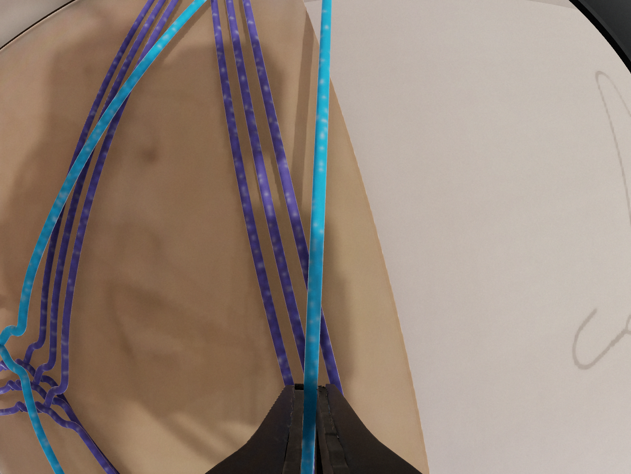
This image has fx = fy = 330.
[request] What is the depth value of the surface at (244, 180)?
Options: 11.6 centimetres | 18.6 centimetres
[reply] 11.6 centimetres
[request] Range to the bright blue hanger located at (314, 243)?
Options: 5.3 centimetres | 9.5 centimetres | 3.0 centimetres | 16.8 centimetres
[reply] 9.5 centimetres
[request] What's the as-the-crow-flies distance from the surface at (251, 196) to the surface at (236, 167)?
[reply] 1.2 centimetres
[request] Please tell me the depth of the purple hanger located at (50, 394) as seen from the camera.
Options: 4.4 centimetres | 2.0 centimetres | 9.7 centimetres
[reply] 9.7 centimetres
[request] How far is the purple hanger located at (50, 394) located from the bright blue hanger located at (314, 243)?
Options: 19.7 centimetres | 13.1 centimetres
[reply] 13.1 centimetres
